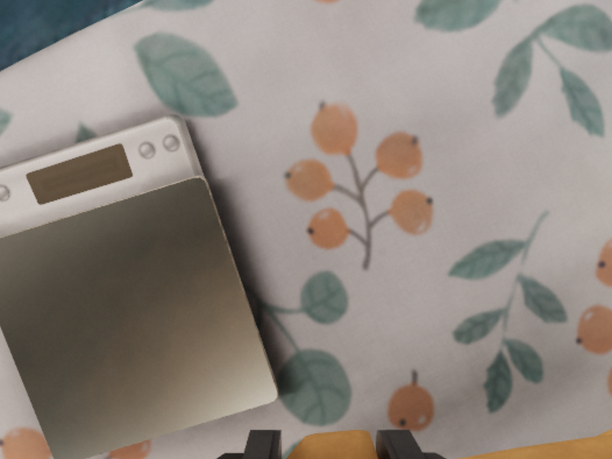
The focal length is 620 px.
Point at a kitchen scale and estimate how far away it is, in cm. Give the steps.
Location: (65, 232)
Edge pixels: (64, 146), (163, 435)
Size in pixels = √((163 − 64)² + (435 − 146)²) = 305 px
Real size ≈ 12.4 cm
Depth = focal length × real size / size in pixels = 620 × 12.4 / 305 = 25.2 cm
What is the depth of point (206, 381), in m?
0.251
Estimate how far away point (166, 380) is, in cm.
25.1
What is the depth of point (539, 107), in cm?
25.4
